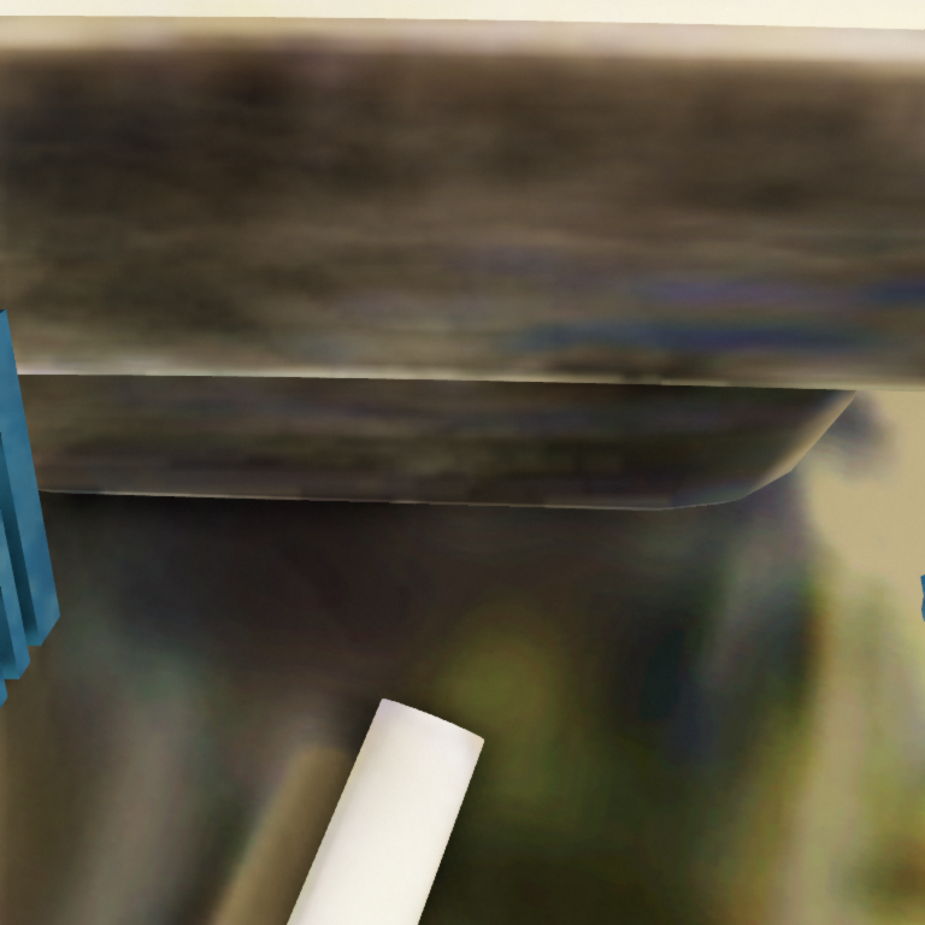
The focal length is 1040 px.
Question: Left of the end effector or right of it, where's the point at (818, 511)?
(A) right
(B) left
Answer: (A)

Question: The gripper tips — how far from the white cylinder at (396, 838)?
(A) 2.9 inches
(B) 4.8 inches
Answer: (A)

Question: What's the straight-line gap from fingertip to the point at (787, 389)?
(A) 2.0 inches
(B) 17.0 inches
(C) 4.1 inches
(D) 8.4 inches
Answer: (A)

Question: What is the current distance between the fingertips and the point at (471, 448)?
(A) 6.2 inches
(B) 1.9 inches
(C) 3.4 inches
Answer: (B)

Question: How far ahead of your fingertips is the point at (818, 511), counting only the way the gripper faces?
(A) 5.1 inches
(B) 2.9 inches
(C) 1.6 inches
(D) 0.9 inches
Answer: (B)

